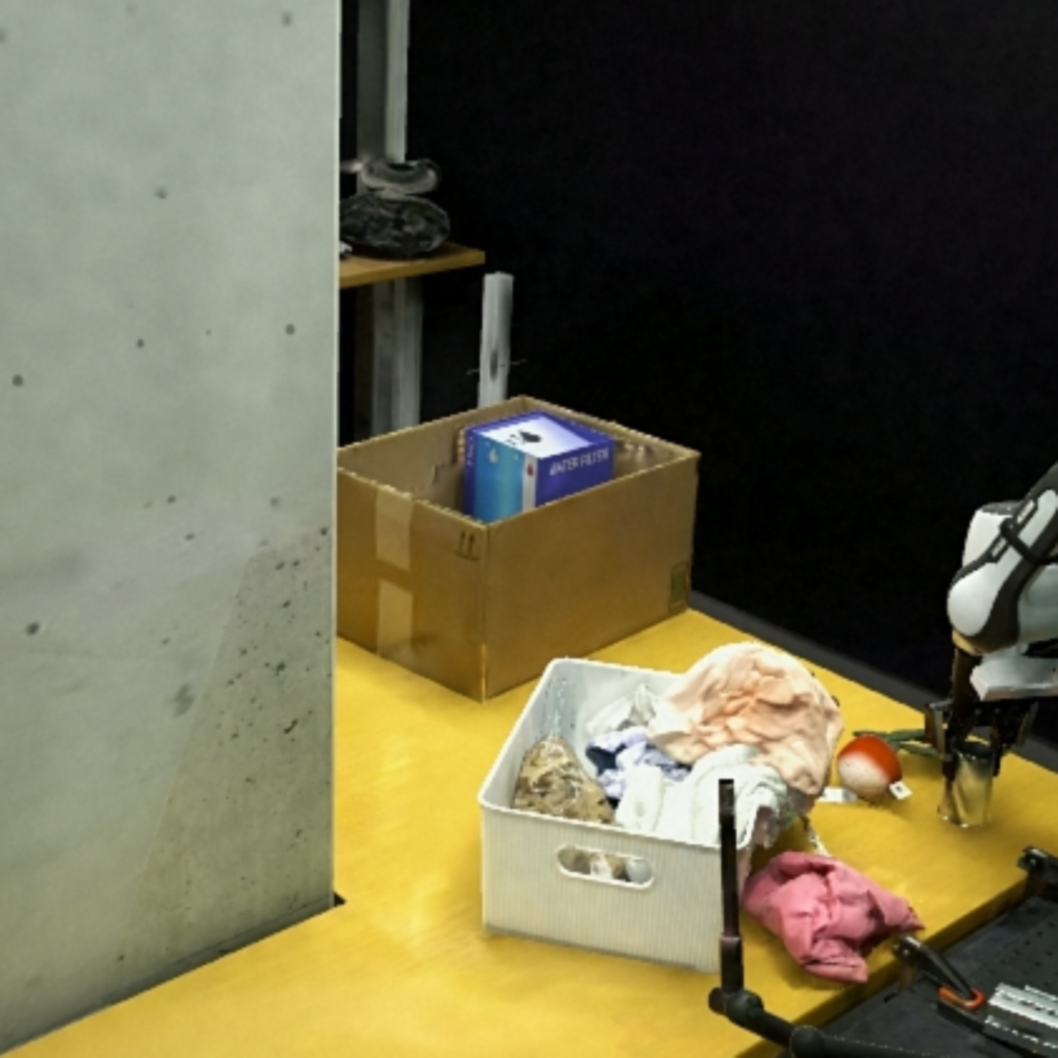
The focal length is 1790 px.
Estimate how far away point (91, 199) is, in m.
1.532
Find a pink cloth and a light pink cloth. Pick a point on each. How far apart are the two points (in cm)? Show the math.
Pink cloth: pixel (835, 918), depth ≈ 190.7 cm
Light pink cloth: pixel (757, 704), depth ≈ 198.4 cm
Offset across the image ≈ 23.1 cm
Depth offset = 198.4 - 190.7 = 7.7 cm
Distance = √(offset across the image² + depth offset²) = √(23.1² + 7.7²) = 24.3 cm
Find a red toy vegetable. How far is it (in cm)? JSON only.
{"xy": [863, 770], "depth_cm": 223.7}
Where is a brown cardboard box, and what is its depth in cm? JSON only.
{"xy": [616, 584], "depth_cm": 261.4}
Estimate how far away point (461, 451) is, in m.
2.822
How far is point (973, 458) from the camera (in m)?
3.955
